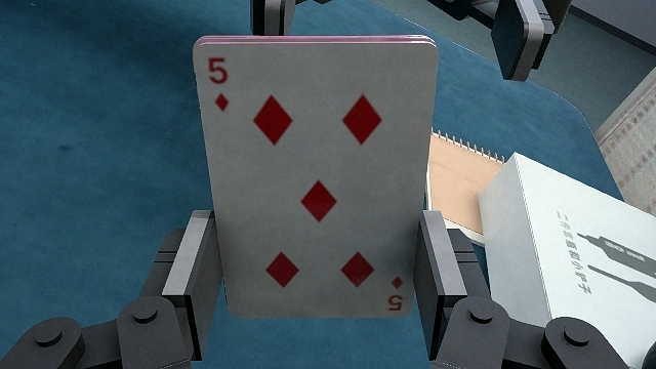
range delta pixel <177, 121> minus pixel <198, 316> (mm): 287
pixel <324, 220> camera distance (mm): 150
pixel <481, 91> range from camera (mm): 732
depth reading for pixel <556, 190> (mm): 451
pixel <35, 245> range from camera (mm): 290
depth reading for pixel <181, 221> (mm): 344
